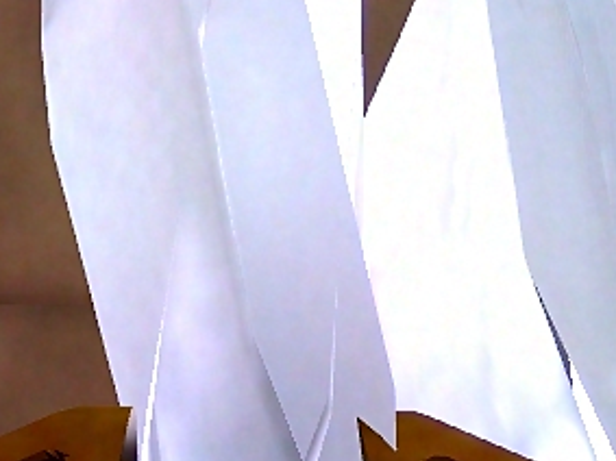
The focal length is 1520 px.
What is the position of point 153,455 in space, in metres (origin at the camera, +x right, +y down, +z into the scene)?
(-0.011, 0.016, 0.106)

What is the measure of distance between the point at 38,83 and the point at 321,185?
0.06 metres

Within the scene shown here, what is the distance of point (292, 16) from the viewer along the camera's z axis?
0.12m

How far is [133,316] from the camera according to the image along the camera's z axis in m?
0.12

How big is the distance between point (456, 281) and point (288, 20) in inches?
0.97

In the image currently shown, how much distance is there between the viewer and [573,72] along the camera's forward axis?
141 millimetres

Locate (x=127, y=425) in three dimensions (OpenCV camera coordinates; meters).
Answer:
(-0.012, 0.013, 0.103)

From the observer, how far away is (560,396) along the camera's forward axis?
10.4 cm

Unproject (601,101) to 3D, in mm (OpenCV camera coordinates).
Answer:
(27, -12, 140)

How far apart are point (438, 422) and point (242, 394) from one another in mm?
14

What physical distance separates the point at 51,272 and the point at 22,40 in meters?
0.05

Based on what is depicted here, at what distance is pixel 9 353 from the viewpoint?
20.2 cm

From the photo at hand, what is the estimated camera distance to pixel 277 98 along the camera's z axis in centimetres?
11.9

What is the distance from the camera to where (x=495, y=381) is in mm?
114

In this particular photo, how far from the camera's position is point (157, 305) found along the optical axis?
11.6cm

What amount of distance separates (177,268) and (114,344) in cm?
1.7

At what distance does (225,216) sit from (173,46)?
0.02 metres

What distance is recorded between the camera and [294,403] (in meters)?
0.11
